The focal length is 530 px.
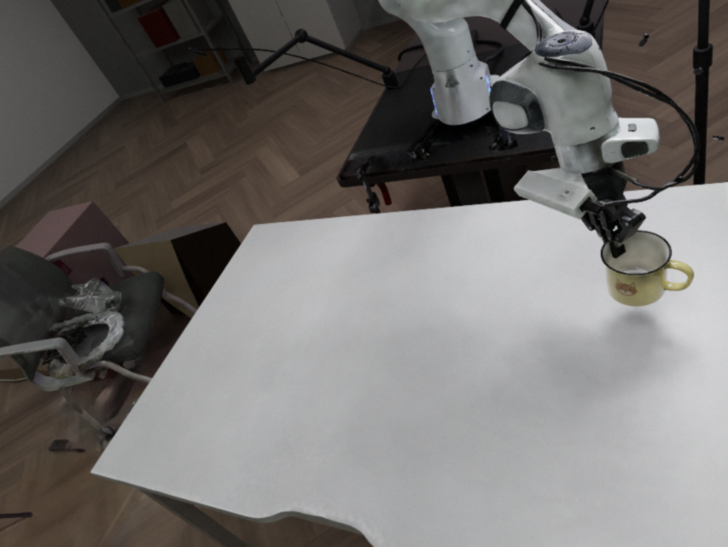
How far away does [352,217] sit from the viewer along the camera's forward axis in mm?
1447

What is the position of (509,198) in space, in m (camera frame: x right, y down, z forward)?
(0.578, -0.298, 2.133)

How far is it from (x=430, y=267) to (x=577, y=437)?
492mm

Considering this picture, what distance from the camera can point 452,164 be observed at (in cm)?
134.2

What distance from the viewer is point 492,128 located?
137.6 centimetres

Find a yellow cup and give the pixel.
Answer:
[626,284]

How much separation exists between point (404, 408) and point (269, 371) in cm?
34.3

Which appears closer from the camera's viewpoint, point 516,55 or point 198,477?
point 198,477

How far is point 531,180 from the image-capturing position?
0.802 metres

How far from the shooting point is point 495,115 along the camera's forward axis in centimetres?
80.9

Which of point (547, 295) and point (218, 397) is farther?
point (218, 397)

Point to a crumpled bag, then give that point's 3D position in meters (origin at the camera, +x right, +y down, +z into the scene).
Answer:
(107, 299), at (-1.029, 0.104, 2.091)

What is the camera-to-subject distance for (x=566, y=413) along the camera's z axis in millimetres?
837

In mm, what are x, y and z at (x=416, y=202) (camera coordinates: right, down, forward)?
(264, -357, 2666)

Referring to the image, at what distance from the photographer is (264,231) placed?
1.571 m

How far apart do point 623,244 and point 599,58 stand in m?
0.307

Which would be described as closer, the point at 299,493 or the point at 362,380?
the point at 299,493

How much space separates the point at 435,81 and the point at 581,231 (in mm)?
530

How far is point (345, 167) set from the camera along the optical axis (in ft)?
4.984
